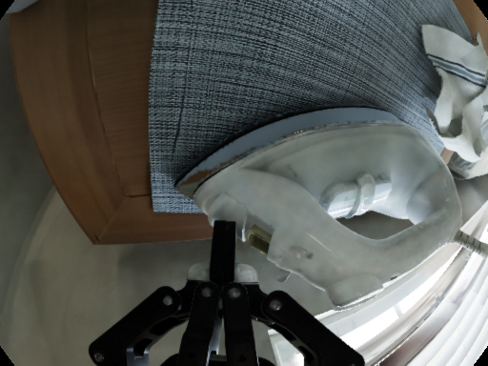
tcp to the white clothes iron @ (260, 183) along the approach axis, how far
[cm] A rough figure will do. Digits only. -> 2
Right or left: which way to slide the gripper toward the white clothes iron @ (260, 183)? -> right
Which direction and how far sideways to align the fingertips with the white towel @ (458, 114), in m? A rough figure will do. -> right 0.27
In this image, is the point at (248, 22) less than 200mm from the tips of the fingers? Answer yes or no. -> Yes
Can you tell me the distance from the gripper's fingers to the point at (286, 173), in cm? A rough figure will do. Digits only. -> 5
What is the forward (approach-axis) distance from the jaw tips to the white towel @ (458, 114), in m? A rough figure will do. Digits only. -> 0.08
